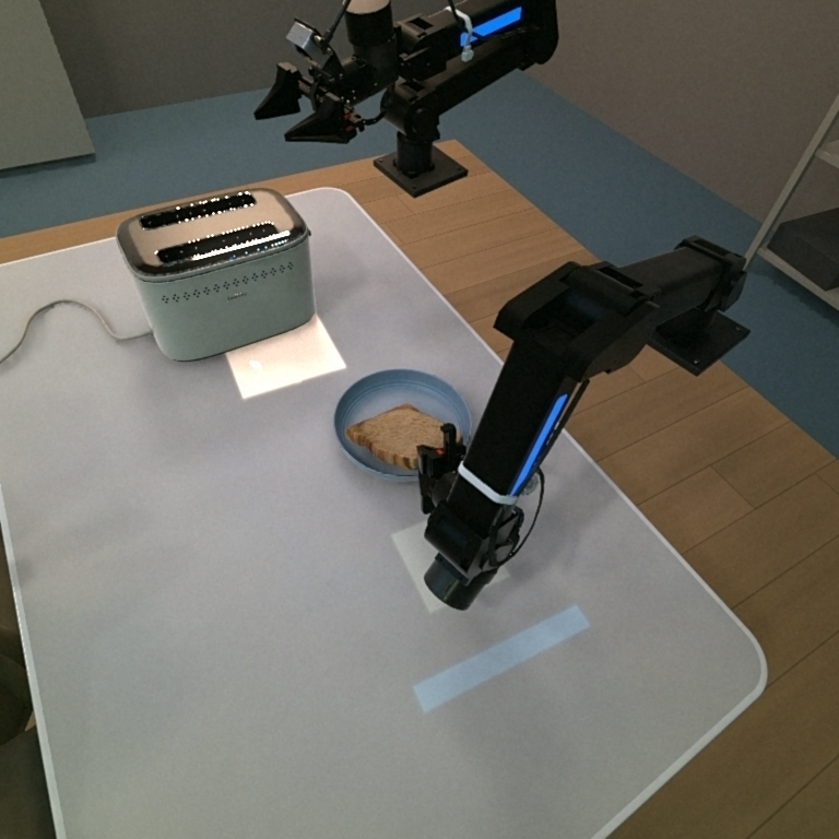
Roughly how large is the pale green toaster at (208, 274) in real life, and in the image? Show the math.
Actual span ≈ 26.9 cm
Endpoints: (138, 298), (309, 241)
Apparent span = √((309 - 138)² + (298 - 241)²) = 180 px
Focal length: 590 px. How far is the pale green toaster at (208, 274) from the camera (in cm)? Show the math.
Depth = focal length × actual span / apparent span = 590 × 26.9 / 180 = 88.2 cm
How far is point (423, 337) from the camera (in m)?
1.051
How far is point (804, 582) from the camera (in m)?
1.614
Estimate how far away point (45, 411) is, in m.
0.897
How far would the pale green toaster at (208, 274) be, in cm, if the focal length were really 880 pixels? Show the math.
Depth = focal length × actual span / apparent span = 880 × 26.9 / 180 = 131.5 cm
